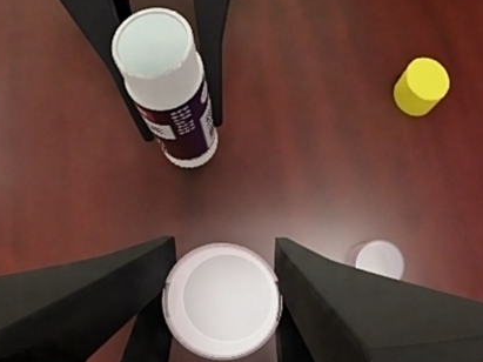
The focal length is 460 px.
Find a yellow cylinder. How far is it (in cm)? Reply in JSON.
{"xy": [414, 98], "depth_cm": 23.8}
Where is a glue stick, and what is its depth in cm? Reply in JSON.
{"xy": [168, 91], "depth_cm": 12.8}
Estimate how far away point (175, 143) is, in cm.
16.8
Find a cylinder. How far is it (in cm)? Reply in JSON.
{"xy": [229, 308], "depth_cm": 9.1}
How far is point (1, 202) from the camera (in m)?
0.238
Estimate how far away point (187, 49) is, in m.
0.121
